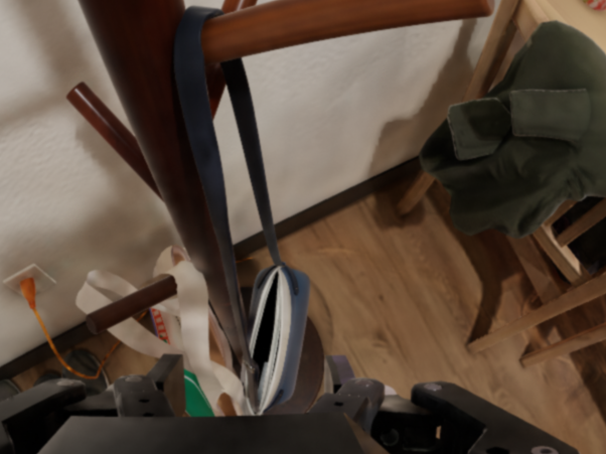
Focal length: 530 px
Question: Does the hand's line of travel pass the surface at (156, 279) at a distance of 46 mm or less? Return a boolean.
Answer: False

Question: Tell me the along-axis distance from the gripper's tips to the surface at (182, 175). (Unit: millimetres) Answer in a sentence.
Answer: Moving straight along its axis, the tool tip reaches the level of the surface at (182, 175) after 112 mm.

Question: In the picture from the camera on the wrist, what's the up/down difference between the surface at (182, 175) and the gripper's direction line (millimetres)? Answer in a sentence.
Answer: In the gripper frame, the vertical correction needed to align with the surface at (182, 175) is 84 mm up.

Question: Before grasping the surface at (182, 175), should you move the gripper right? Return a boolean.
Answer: False

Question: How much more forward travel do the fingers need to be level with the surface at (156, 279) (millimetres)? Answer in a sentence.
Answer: The approach depth from the fingertips to the surface at (156, 279) is about 335 mm.

